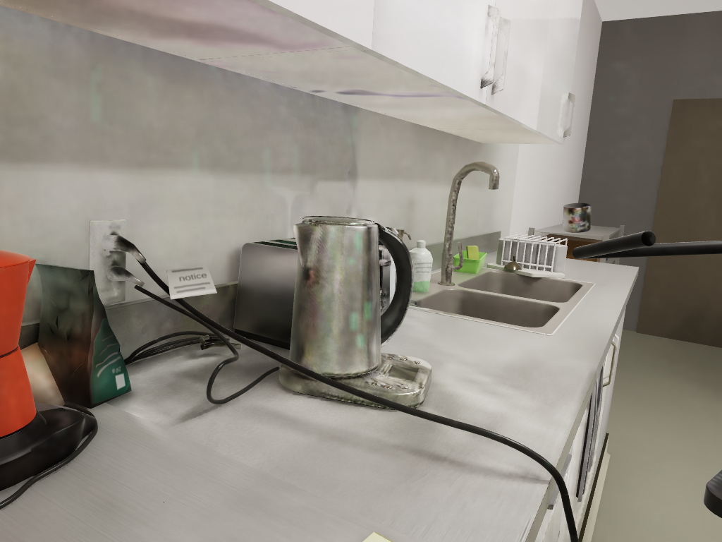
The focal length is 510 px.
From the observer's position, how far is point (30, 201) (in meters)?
0.676

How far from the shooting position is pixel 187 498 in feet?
1.632

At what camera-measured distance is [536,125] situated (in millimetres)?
1605

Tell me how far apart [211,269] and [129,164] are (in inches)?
9.93

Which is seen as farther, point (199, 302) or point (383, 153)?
point (383, 153)

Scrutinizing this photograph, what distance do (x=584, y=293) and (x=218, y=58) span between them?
1.294 meters

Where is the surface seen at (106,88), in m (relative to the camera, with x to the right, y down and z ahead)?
(-0.369, -0.265, 0.744)

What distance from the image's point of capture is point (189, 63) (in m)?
0.860

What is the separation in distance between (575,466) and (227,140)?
1.032 metres

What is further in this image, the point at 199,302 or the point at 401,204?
the point at 401,204

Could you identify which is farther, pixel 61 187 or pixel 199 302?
pixel 199 302

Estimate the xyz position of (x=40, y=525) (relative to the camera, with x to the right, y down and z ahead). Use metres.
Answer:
(-0.281, 0.223, 0.449)

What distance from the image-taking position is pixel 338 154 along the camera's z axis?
4.204 feet

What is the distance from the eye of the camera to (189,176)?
0.893 meters

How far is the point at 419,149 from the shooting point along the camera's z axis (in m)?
1.678

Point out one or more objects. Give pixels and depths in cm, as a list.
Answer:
- cabinet door (441,39): 90.8 cm
- steel kettle (331,272): 72.7 cm
- dish rack (534,274): 186.0 cm
- black power cable (257,347): 68.9 cm
- coffee bag (61,339): 66.9 cm

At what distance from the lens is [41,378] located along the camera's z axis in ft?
2.179

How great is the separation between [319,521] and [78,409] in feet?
1.212
